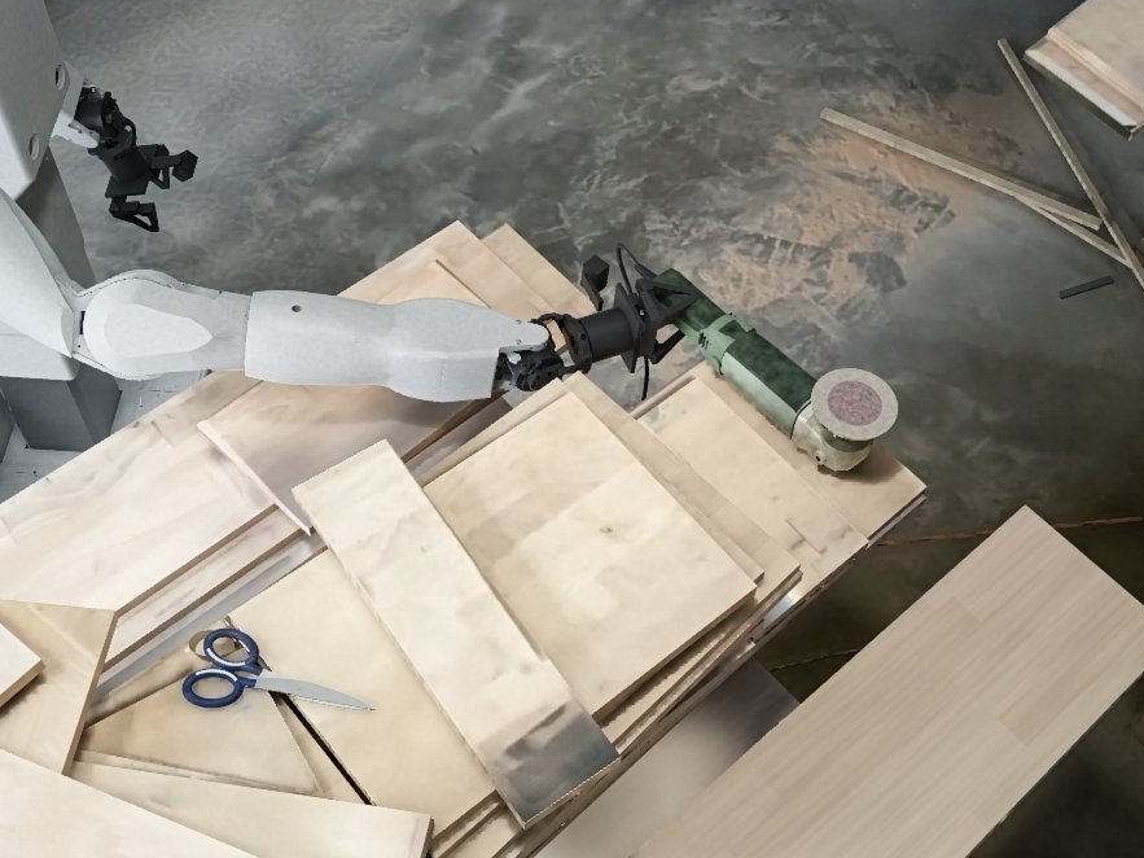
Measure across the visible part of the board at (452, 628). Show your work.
True span ≈ 10.5 cm
Edge pixels: (407, 660), (501, 595)
Span in the image = sqrt((501 - 407)^2 + (660 - 595)^2) = 114 px
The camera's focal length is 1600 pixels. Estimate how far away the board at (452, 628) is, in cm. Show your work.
Depth = focal length * true span / span in the image = 1600 * 10.5 / 114 = 147.4 cm
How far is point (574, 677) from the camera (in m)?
1.507
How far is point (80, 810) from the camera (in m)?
1.297
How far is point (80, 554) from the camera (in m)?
1.797
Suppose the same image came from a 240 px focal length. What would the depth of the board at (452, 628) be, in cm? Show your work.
Depth = focal length * true span / span in the image = 240 * 10.5 / 114 = 22.1 cm
